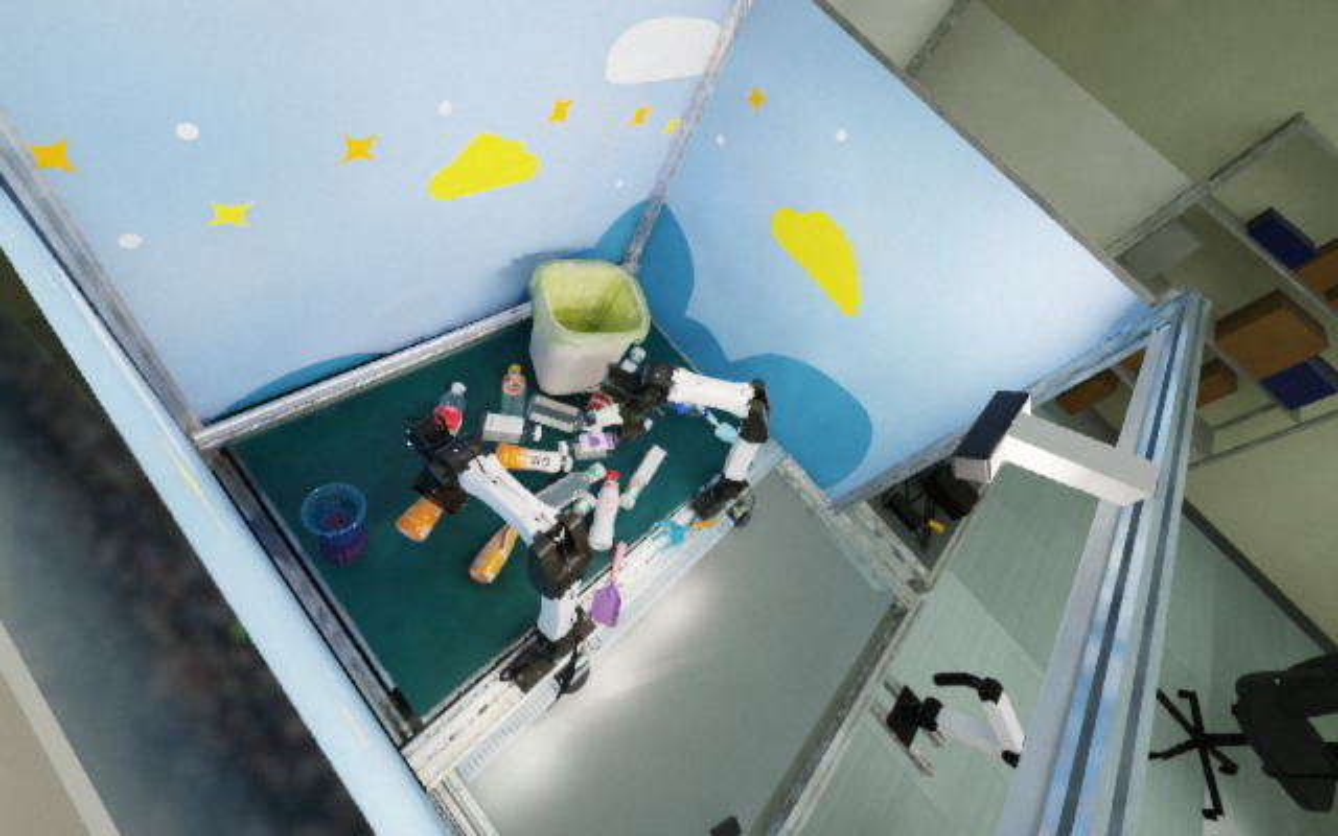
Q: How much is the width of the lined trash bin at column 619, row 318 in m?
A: 0.29 m.
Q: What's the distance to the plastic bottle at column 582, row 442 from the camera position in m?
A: 1.36 m.
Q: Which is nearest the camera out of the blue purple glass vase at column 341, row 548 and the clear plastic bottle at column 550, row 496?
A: The blue purple glass vase.
